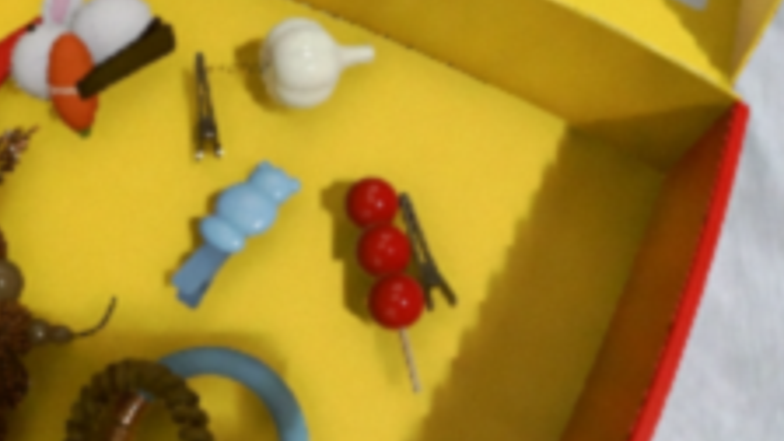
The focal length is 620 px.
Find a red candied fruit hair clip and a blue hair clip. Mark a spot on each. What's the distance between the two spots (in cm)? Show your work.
Red candied fruit hair clip: pixel (379, 211), depth ≈ 19.5 cm
Blue hair clip: pixel (232, 208), depth ≈ 19.5 cm
Difference in the image plane ≈ 4.8 cm
Depth difference = 19.5 - 19.5 = 0.0 cm
Total distance = √(difference in the image plane² + depth difference²) = √(4.8² + 0.0²) = 4.8 cm
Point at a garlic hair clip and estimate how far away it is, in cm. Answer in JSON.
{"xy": [302, 47], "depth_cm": 19.9}
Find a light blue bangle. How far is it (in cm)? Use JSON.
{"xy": [211, 362], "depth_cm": 18.0}
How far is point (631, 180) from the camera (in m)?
0.225
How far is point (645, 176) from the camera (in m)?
0.227
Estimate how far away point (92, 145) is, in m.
0.214
